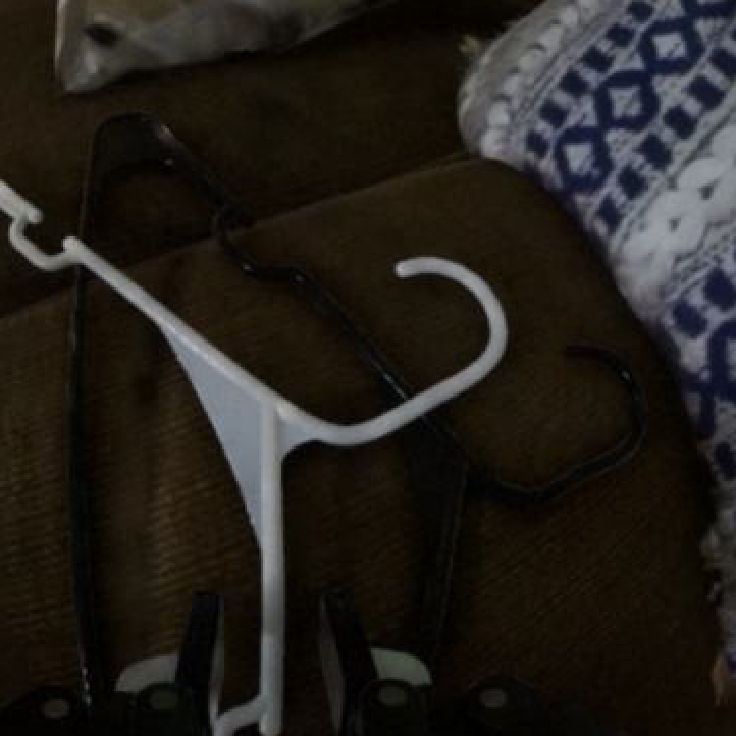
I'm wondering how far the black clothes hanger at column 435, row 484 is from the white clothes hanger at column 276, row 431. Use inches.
2.2
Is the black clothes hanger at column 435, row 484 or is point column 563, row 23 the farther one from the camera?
point column 563, row 23
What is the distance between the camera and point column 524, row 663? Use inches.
5.6
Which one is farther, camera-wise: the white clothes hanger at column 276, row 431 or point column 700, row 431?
point column 700, row 431
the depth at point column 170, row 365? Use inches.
6.5
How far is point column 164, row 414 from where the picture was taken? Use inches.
6.2
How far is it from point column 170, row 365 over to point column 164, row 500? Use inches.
2.0
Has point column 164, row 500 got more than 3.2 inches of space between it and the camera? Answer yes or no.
yes
